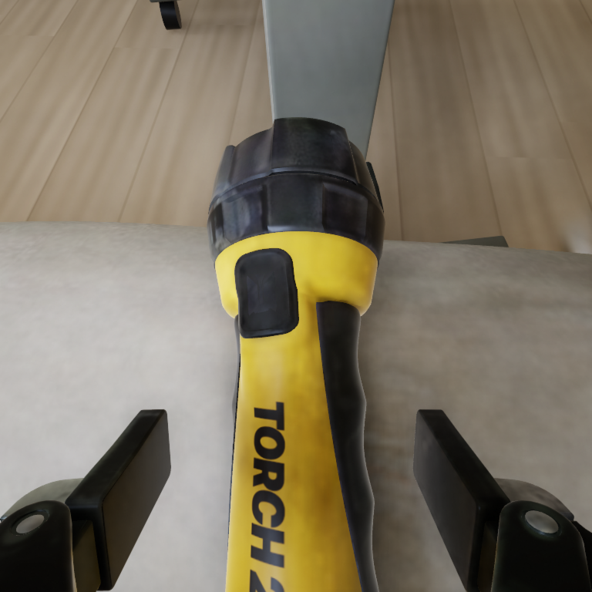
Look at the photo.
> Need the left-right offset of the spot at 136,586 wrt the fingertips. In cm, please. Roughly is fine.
6 cm to the left
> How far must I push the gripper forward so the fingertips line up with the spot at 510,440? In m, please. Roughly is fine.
0.02 m
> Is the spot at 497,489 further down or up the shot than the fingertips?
Down
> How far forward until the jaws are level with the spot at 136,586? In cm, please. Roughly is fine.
1 cm
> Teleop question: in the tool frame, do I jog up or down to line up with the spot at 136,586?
Down
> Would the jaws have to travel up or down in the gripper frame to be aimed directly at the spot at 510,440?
Down
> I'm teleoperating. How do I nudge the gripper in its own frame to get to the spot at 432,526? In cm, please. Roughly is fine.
5 cm to the right, 4 cm down and 1 cm forward
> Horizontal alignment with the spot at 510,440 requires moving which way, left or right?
Right
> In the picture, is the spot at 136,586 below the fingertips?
Yes
